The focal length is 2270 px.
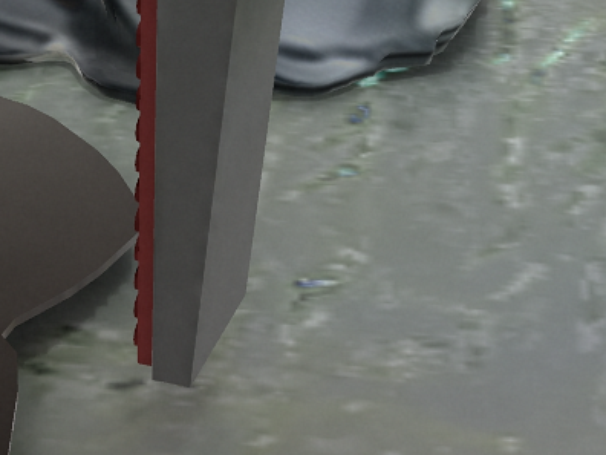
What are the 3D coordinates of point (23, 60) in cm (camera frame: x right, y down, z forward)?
(-4.5, -2.7, 36.3)

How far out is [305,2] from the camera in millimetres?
369

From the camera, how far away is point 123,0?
35.9 centimetres

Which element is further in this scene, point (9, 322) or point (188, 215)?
point (9, 322)

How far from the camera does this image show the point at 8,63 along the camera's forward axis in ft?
1.189

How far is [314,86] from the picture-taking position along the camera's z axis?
14.04 inches

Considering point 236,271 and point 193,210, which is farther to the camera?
point 236,271

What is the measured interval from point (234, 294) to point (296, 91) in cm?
8.6

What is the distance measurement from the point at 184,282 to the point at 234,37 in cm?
3.1

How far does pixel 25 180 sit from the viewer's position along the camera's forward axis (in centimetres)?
31.7

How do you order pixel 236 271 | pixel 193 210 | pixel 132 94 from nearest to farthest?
pixel 193 210, pixel 236 271, pixel 132 94

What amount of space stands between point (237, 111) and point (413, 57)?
0.383 ft

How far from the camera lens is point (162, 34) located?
0.243 m

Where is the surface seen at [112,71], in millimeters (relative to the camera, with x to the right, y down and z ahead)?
(-30, -25, 358)

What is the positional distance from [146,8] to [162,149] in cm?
1.6

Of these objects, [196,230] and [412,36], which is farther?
[412,36]

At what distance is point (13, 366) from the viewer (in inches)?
10.79

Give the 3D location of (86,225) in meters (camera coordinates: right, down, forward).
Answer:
(-0.029, 0.000, 0.306)

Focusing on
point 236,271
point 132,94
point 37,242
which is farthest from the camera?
point 132,94

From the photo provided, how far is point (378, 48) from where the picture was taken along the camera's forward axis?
36.4 centimetres

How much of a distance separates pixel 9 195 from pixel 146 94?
0.225ft

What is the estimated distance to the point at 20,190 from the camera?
1.029 ft

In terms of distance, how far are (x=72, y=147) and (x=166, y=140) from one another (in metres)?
0.081
